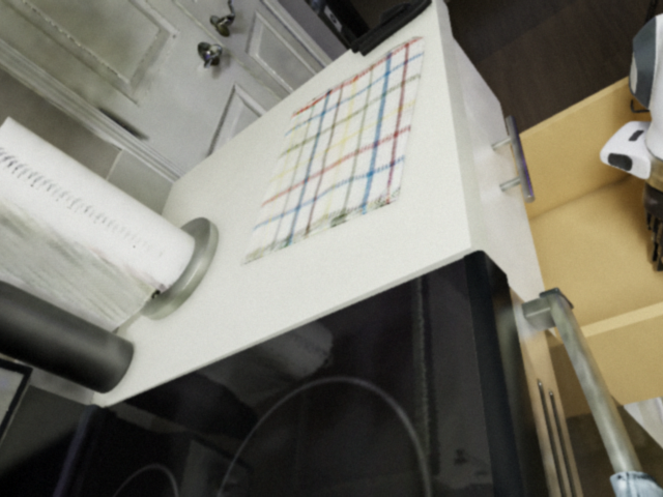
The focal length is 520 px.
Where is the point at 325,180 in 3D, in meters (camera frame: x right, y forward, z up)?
(-0.007, 0.640, 0.083)

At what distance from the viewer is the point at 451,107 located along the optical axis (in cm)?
55.2

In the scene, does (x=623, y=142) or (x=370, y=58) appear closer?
(x=623, y=142)

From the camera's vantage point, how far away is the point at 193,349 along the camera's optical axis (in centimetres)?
64.5

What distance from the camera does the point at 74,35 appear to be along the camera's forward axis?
3.517ft

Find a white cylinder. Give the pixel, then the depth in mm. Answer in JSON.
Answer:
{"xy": [202, 253], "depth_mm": 738}

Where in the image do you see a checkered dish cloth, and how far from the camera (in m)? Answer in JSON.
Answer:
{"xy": [365, 141], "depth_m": 0.626}

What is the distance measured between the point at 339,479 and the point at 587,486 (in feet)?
0.64

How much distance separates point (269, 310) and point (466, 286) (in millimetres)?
244

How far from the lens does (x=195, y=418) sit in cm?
56.2

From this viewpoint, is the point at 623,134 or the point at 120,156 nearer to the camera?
the point at 623,134

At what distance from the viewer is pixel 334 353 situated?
471 millimetres

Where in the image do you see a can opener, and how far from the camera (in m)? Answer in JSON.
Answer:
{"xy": [391, 24], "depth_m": 0.731}

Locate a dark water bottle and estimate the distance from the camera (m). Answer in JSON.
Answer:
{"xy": [42, 341], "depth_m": 0.666}

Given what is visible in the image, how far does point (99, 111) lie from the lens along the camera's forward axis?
1041mm

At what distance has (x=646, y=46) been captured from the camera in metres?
0.57

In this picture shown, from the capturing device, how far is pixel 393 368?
1.364 feet

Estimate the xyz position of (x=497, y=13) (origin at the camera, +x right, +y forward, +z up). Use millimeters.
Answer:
(740, 2320, 1044)

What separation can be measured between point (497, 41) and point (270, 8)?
997 mm

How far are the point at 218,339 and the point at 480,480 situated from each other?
0.37 metres

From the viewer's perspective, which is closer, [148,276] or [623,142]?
[623,142]
